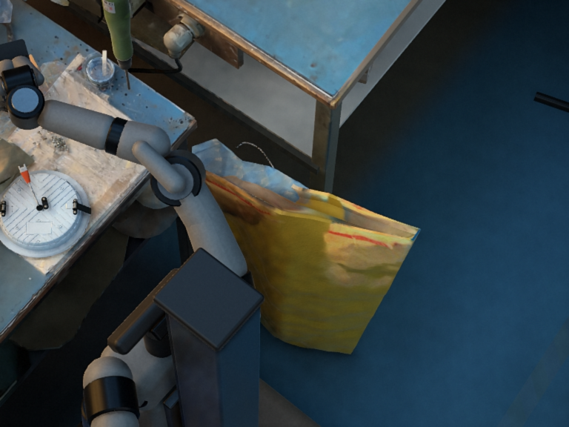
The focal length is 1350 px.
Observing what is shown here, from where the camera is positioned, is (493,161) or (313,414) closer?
(313,414)

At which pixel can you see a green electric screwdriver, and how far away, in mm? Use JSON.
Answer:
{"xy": [111, 7], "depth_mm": 2215}

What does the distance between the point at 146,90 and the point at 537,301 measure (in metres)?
1.234

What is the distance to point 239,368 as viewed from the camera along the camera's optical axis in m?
2.138

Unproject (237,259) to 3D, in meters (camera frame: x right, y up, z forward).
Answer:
(-0.081, -0.079, 2.308)

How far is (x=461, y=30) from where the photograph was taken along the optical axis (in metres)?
3.669

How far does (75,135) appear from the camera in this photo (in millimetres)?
2274

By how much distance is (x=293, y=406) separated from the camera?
2.993 meters

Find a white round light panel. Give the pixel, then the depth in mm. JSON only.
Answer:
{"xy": [44, 219], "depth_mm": 2444}

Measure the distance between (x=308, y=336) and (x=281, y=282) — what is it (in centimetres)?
34.2

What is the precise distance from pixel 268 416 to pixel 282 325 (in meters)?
0.213

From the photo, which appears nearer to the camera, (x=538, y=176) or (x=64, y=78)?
(x=64, y=78)

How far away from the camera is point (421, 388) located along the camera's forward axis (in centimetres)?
321.8

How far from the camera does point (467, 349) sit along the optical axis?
326.4cm

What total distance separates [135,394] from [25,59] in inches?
24.34

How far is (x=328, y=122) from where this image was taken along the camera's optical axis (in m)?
2.753

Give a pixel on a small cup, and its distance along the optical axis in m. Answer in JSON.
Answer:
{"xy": [95, 75], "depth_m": 2.603}

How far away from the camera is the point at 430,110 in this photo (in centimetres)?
355.5

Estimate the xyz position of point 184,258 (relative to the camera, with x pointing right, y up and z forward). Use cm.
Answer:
(-23.2, -10.4, 312.0)

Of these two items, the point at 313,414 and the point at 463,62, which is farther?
the point at 463,62
